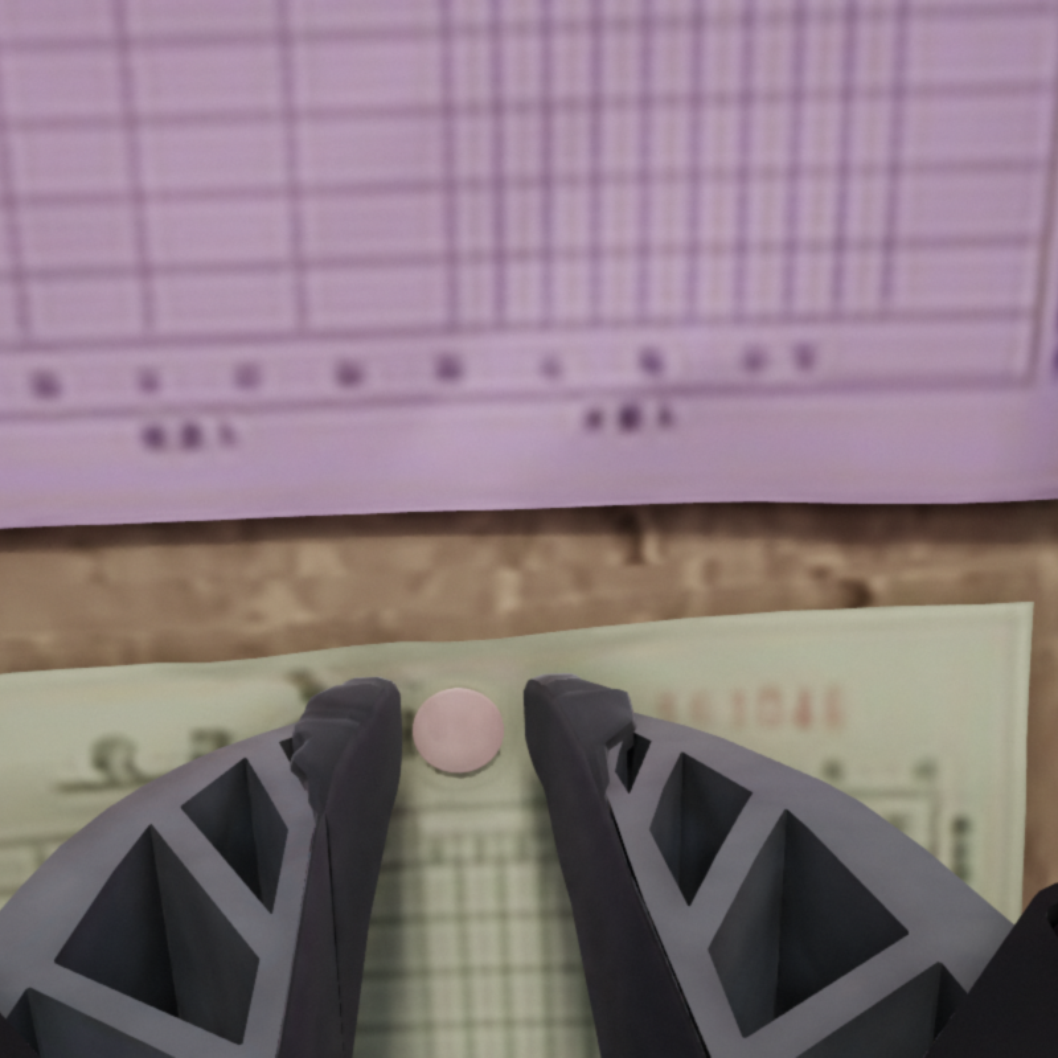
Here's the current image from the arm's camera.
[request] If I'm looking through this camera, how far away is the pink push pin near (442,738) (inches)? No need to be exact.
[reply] I'd estimate 5 inches.
